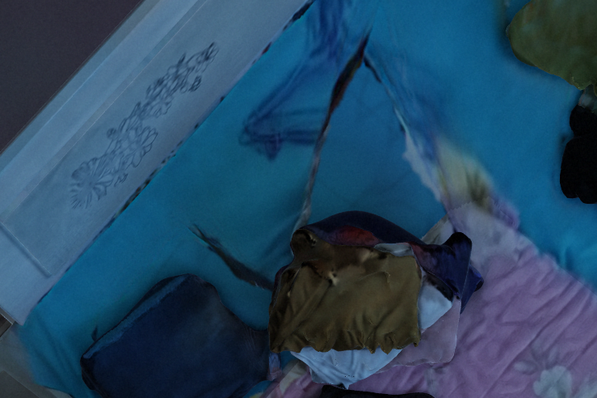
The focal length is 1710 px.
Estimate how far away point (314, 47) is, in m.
3.32
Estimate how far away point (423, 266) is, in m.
3.03
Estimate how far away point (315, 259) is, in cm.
303.3
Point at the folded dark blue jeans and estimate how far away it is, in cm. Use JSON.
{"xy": [188, 379], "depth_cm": 314.7}
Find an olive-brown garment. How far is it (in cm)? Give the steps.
Location: (343, 292)
Edge pixels: (273, 290), (418, 294)
Size in pixels = √((418 - 273)² + (294 - 290)²) = 145 px
Real size ≈ 27.2 cm
Depth = focal length · real size / size in pixels = 1710 · 27.2 / 145 = 320.8 cm
